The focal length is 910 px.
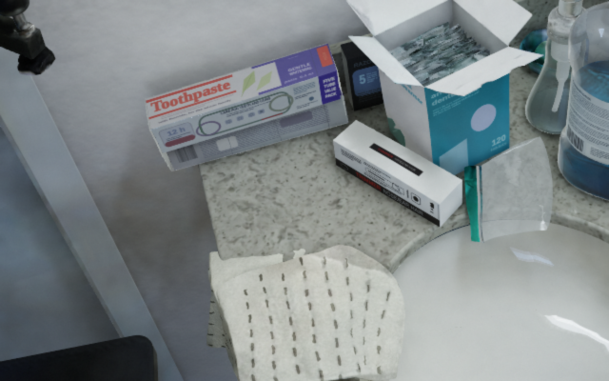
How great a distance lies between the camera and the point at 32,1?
96.8cm

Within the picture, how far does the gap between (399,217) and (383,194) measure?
38mm

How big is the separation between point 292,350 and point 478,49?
376 millimetres

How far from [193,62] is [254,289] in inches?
11.44

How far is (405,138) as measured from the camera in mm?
1051

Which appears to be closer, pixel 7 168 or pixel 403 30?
pixel 403 30

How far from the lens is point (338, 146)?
1.041m

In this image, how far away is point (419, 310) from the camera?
102.3cm

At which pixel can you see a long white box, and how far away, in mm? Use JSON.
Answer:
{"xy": [422, 187], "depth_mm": 980}

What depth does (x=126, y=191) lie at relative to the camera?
47.71 inches

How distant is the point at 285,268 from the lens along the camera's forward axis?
3.213 feet

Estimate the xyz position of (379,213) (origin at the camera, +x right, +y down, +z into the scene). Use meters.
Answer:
(0.084, 0.026, 1.017)

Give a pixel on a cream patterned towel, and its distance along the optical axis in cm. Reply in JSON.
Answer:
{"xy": [357, 297], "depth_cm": 94.4}

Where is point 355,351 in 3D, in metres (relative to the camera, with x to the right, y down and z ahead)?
(0.051, 0.160, 0.902)

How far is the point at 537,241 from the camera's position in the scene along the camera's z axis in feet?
3.393

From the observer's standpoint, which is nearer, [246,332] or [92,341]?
[246,332]

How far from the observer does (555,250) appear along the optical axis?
1034 millimetres

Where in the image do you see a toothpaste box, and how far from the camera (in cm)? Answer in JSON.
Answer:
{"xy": [266, 103], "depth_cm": 104.3}

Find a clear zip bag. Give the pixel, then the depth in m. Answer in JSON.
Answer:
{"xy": [500, 202], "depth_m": 0.992}

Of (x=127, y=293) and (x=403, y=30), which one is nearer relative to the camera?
(x=403, y=30)

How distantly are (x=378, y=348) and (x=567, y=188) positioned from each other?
28.6 cm
